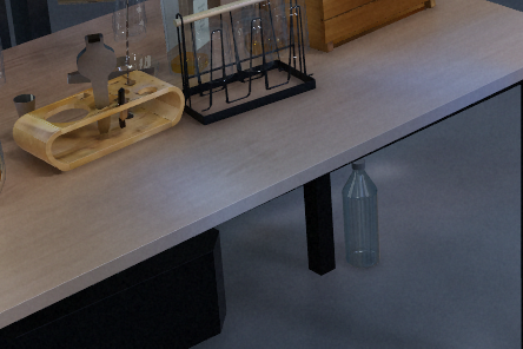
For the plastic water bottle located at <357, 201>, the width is 0.08 m.
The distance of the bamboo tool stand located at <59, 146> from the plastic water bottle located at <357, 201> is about 1.16 m.
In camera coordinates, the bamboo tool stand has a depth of 2.64 m.
